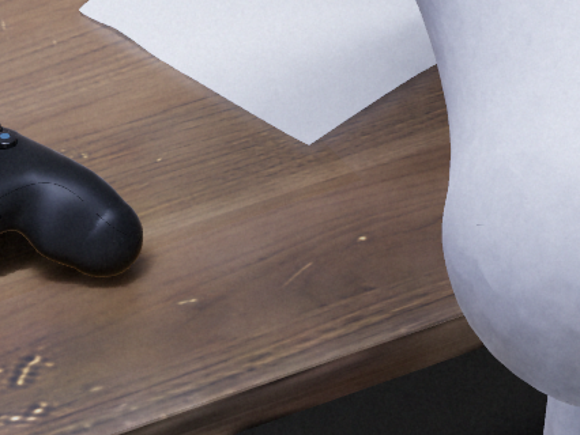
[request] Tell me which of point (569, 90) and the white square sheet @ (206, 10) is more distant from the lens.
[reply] The white square sheet @ (206, 10)
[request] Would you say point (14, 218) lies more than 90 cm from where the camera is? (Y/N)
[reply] Y
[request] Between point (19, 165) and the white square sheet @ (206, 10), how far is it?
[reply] 21 cm
